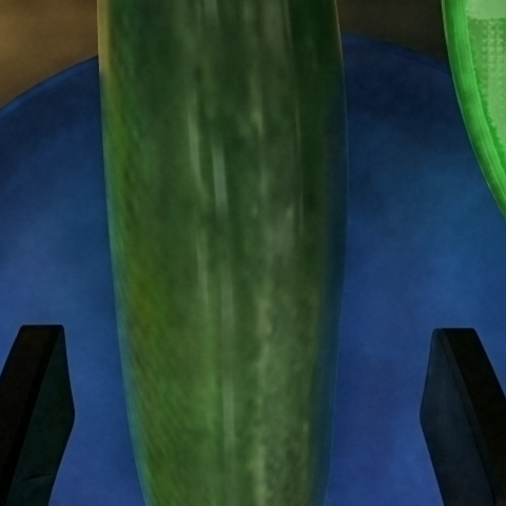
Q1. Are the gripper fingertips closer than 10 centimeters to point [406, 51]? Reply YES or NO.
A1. YES

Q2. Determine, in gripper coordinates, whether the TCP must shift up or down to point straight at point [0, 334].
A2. down

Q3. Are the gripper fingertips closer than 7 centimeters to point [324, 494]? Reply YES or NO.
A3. YES

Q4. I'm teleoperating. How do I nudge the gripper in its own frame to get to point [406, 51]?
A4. right 3.0 centimeters, up 4.4 centimeters, forward 3.4 centimeters

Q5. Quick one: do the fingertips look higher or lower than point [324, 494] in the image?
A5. higher

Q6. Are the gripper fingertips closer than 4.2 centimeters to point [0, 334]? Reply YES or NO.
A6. NO

